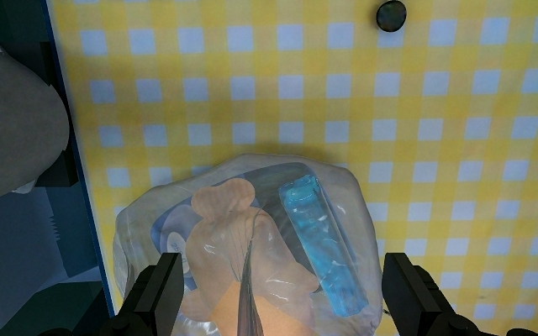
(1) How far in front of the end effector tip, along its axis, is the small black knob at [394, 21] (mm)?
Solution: about 257 mm
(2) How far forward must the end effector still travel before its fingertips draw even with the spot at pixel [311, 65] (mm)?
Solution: about 289 mm
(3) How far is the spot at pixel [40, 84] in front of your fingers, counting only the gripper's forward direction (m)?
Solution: about 0.273 m
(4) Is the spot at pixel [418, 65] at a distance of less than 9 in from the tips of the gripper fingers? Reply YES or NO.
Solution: NO
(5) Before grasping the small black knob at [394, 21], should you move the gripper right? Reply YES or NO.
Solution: YES
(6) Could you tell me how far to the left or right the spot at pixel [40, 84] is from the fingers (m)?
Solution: left by 0.258 m
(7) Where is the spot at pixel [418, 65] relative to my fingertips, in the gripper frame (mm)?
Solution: right by 161 mm, then up by 63 mm, then forward by 286 mm
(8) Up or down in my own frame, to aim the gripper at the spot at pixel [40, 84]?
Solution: up
